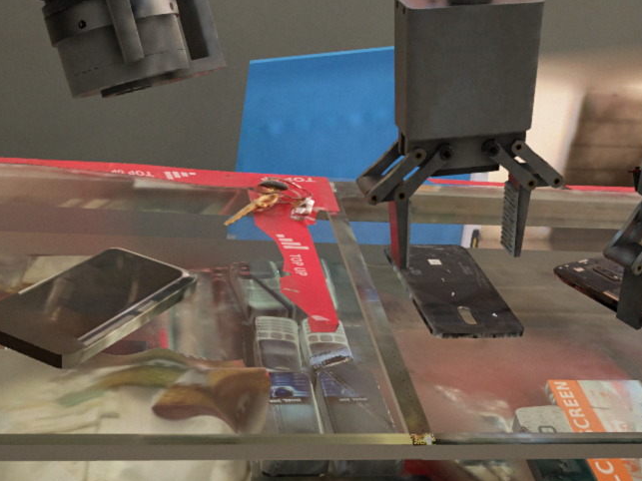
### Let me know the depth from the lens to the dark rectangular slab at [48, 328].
Maybe 784 mm.

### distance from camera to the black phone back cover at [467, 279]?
About 938 mm from the camera.

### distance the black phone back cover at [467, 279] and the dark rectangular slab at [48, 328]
350 mm or so.

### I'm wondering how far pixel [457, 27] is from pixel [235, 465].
I'd say 336 mm.

